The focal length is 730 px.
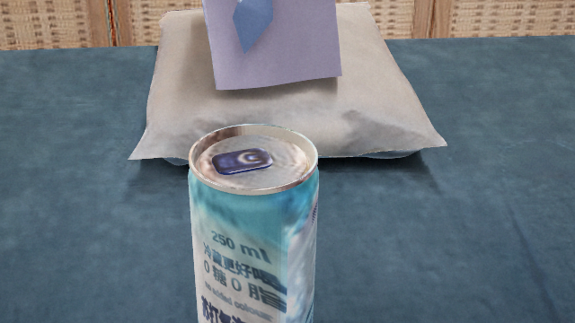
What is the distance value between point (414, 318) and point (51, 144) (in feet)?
1.08

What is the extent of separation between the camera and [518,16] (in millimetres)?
1147

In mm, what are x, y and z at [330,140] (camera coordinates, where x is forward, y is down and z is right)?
(555, -16, 33)

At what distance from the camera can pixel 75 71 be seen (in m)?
0.71

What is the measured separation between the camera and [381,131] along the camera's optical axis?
55.4 cm

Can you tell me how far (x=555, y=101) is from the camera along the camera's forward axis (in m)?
0.67

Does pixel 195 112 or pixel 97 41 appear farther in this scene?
pixel 97 41

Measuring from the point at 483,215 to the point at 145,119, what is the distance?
29.5 cm

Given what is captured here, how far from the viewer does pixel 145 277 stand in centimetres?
45.4

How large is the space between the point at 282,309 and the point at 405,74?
1.459 ft

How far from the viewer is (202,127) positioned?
546mm

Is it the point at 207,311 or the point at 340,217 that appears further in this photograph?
the point at 340,217

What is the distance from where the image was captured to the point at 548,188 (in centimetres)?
54.5

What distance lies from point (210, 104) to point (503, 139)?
24.6cm

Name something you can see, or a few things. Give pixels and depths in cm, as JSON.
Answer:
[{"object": "light blue drink can", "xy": [260, 254], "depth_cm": 29.4}]

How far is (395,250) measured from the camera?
48.0 cm

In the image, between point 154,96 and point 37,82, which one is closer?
point 154,96

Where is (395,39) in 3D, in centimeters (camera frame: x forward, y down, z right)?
(78.9, -13.2, 11.7)
